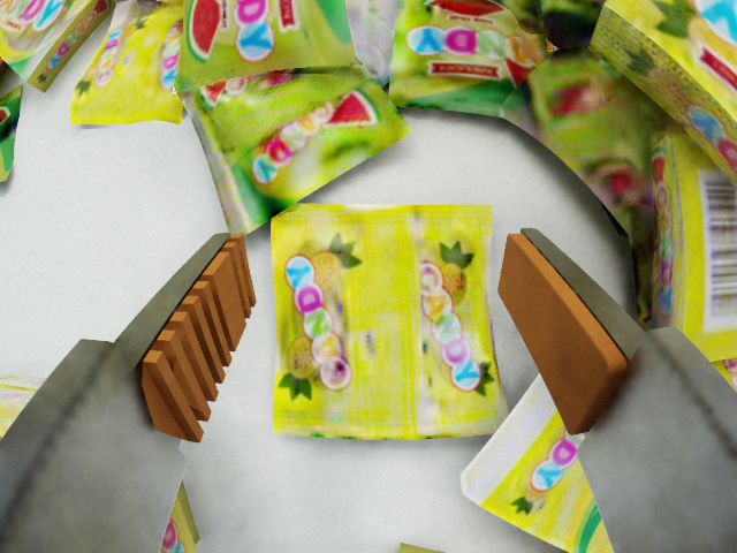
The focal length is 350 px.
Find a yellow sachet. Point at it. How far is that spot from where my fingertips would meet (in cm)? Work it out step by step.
Where the fingertips would meet: pixel (377, 264), depth ≈ 7.0 cm
Yellow sachet: pixel (344, 290), depth ≈ 8.5 cm
Forward = object depth − fingertip depth = 8.5 − 7.0 = 1.5 cm
Right of the fingertips ≈ -0.7 cm
Down from the fingertips ≈ 0.6 cm
Straight-line distance = √(forward² + right² + down²) = √(1.5² + (-0.7)² + 0.6²) = 1.8 cm
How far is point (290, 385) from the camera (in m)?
0.086
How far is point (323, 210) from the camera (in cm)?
9.3
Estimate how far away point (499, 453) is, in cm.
6.9
